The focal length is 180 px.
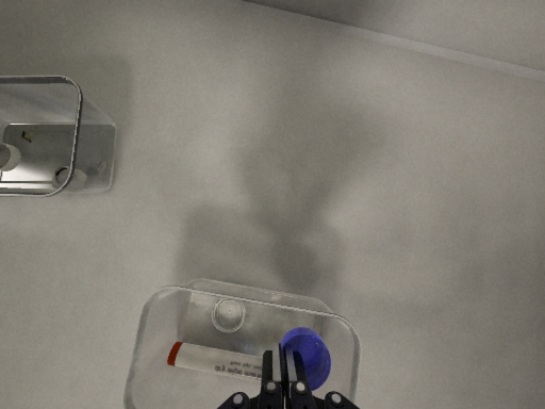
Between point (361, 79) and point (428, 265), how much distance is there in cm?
22.2

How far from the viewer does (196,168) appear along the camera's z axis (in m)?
0.205

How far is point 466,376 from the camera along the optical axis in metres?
0.179

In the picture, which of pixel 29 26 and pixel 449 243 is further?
pixel 29 26

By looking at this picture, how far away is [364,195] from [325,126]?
91 millimetres

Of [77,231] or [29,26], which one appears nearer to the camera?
[77,231]

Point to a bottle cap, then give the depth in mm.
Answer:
(233, 312), 185 mm

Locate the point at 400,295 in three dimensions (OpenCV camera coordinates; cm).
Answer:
(13.4, 9.5, 18.7)

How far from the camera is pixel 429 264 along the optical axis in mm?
190

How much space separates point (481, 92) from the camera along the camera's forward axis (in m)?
0.207

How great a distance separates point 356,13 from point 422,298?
318 mm

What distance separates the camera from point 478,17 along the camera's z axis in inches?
6.92

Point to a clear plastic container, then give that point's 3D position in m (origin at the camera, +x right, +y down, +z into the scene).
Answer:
(92, 140), at (-0.175, -0.062, 0.173)

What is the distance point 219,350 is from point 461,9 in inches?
16.03

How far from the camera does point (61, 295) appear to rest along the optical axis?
0.195m

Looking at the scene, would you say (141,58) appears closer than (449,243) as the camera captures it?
No

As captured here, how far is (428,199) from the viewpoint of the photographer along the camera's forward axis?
0.644 ft

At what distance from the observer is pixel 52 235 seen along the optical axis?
201mm

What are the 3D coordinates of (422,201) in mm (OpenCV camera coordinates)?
(164, -3, 196)
